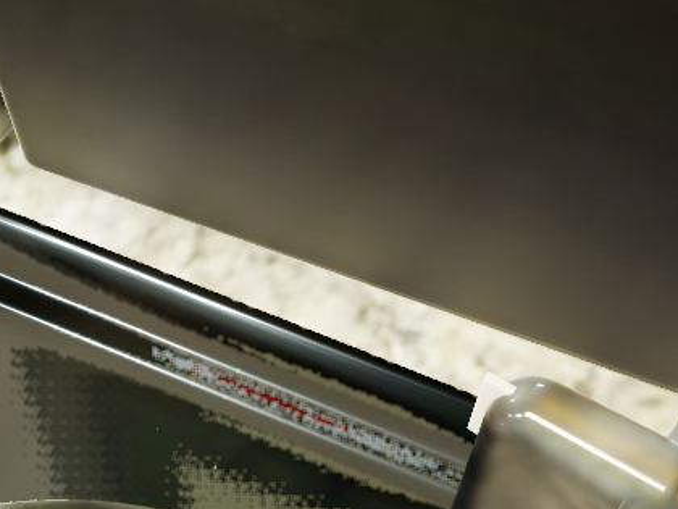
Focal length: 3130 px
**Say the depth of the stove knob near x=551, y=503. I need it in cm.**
36.6

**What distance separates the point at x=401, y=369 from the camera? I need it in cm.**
67.9

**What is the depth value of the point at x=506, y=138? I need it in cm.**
68.9

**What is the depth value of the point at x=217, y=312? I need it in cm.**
69.6

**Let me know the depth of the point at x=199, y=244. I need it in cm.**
79.0

